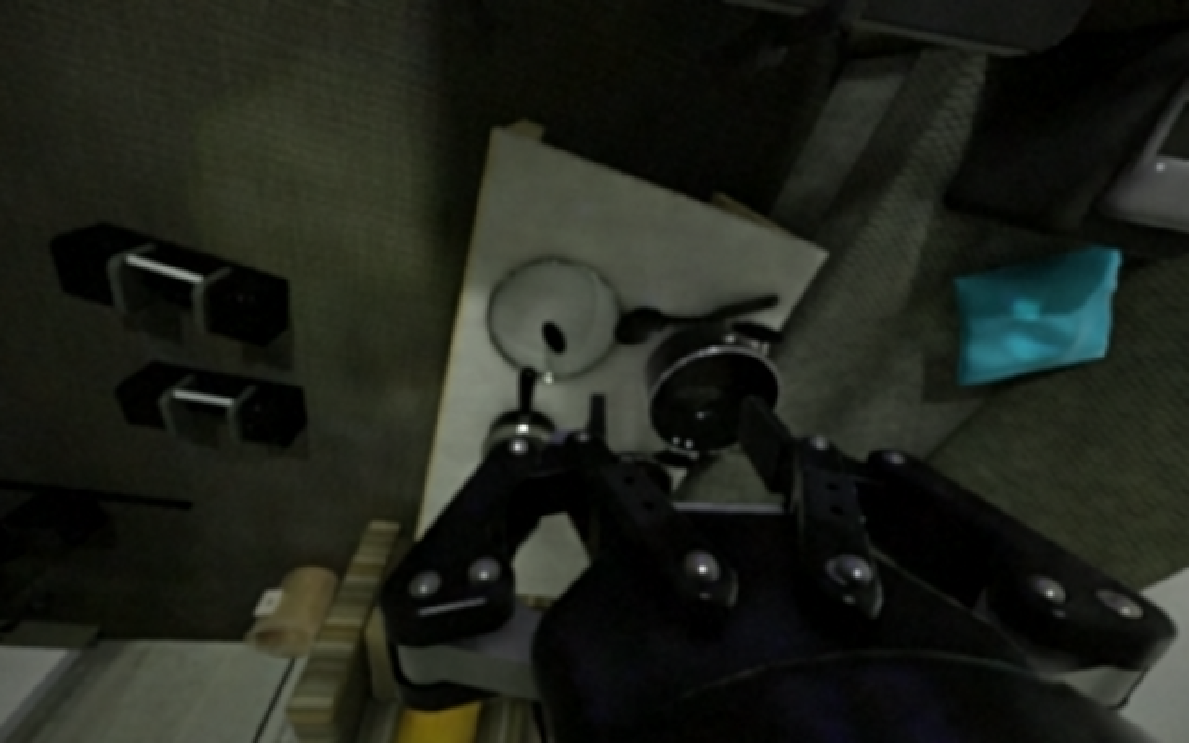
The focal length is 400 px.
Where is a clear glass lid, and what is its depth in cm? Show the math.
Location: (574, 331)
Edge pixels: (487, 310), (612, 328)
Apparent size = √((612 - 487)² + (328 - 310)²) = 126 px
True size ≈ 21.0 cm
Depth = focal length · true size / apparent size = 400 · 21.0 / 126 = 66.7 cm
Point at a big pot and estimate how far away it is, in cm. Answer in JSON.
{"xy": [710, 383], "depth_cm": 78.2}
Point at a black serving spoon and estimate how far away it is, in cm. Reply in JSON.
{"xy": [634, 325], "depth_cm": 69.5}
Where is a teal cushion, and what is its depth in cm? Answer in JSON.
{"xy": [1054, 309], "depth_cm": 65.7}
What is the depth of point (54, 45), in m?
0.790
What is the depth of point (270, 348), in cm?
118.3
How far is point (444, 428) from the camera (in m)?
0.810
